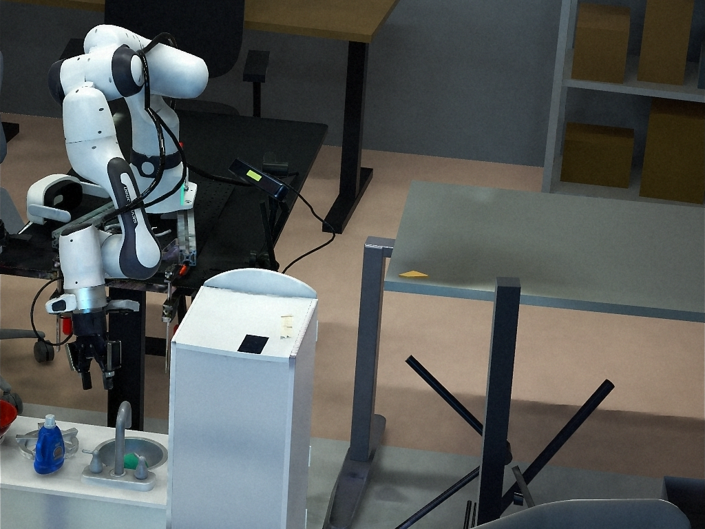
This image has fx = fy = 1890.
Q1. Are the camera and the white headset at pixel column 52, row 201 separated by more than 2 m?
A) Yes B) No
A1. A

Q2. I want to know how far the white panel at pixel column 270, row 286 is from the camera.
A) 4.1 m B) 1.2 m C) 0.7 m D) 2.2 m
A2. A

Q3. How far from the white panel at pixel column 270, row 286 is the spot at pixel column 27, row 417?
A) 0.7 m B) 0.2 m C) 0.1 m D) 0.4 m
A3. A

